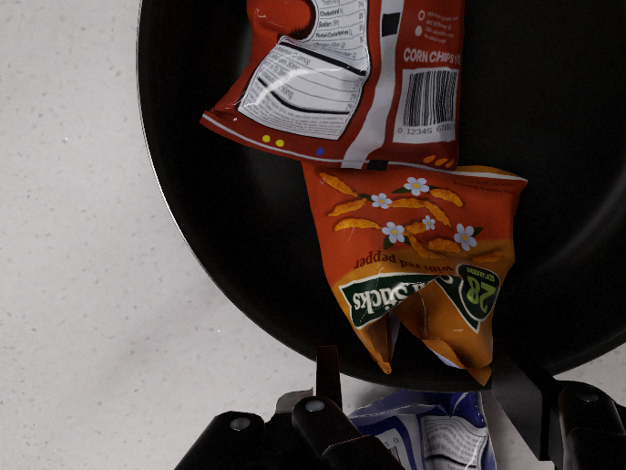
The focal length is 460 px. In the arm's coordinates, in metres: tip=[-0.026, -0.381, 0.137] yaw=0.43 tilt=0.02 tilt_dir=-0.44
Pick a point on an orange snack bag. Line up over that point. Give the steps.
Orange snack bag: at (447, 287)
Going straight down, the gripper lands at: (385, 306)
Error right in the image ~ 0.024 m
Error up in the image ~ 0.016 m
Image right, in the arm's axes = (cos(yaw), sin(yaw)) = (cos(0.43), sin(0.43)) = (0.909, 0.417)
Image up, in the arm's axes = (-sin(yaw), cos(yaw)) = (-0.417, 0.909)
Move = error right * image right + error up * image up = 0.024 * (0.909, 0.417) + 0.016 * (-0.417, 0.909) = (0.015, 0.025) m
Goal = tip + move = (-0.026, -0.381) + (0.015, 0.025) = (-0.011, -0.356) m
Distance to move = sqrt(0.015**2 + 0.025**2) = 0.029 m
Lined up before the move (within 0.02 m)? 0.029 >= 0.02, so no
